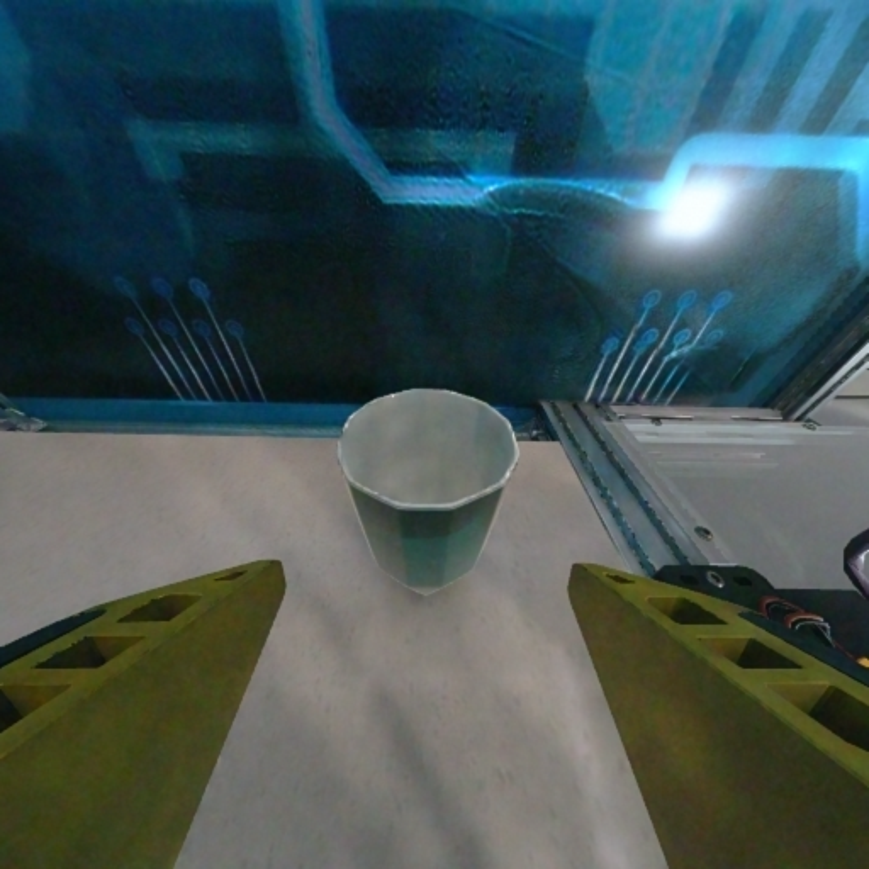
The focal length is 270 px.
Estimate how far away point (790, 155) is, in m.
0.21
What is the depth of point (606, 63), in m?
0.19
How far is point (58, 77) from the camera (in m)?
0.19
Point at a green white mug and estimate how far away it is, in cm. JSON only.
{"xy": [450, 493], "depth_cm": 20.5}
